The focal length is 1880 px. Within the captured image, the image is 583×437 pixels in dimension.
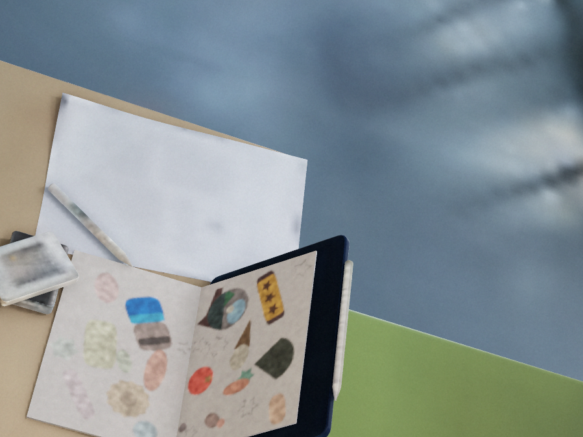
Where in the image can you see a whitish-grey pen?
(118, 254)

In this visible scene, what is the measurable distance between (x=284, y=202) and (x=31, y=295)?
35.5 centimetres

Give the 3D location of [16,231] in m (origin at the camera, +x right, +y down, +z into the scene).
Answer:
(-0.294, 0.014, 2.009)

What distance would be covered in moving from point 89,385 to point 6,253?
16.7 cm

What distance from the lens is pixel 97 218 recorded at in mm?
2075

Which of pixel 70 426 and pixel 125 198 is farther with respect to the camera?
pixel 125 198

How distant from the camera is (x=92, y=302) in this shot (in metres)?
2.003

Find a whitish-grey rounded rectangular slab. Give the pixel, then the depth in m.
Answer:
(45,255), 1.990 m

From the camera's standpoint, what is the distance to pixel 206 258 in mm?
2090

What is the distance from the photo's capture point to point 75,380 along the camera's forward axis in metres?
1.937

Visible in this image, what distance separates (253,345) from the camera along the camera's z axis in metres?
1.951

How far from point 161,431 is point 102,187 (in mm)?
318

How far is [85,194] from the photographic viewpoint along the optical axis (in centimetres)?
209.0

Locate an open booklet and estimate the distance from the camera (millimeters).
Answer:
[228, 375], 1945 millimeters

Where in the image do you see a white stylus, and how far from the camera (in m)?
(349, 279), 1.937 m

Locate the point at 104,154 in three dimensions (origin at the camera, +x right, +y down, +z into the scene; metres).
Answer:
(-0.212, -0.072, 2.131)

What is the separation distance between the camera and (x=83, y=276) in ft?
6.628

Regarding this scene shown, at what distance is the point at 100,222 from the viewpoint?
2074 millimetres

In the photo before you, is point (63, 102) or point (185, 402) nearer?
point (185, 402)

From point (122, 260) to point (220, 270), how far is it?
0.114m

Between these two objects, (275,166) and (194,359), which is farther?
(275,166)
